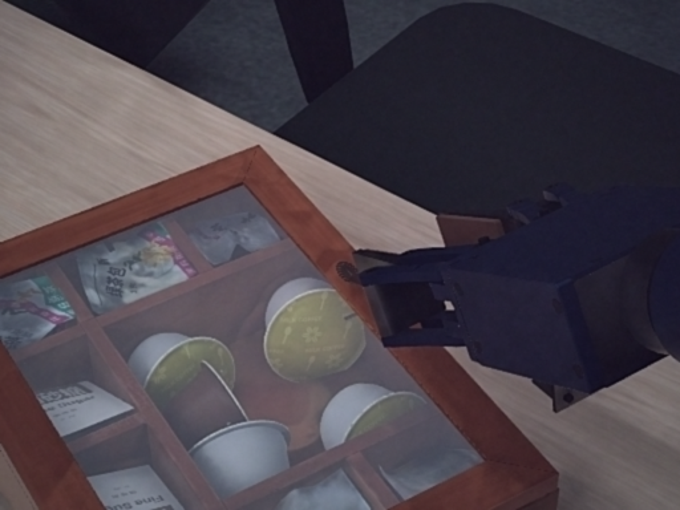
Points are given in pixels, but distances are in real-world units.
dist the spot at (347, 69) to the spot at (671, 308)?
Around 776mm
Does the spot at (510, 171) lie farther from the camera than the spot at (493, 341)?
Yes
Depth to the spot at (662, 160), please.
Around 1136mm
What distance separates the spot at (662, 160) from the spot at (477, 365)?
Around 410mm
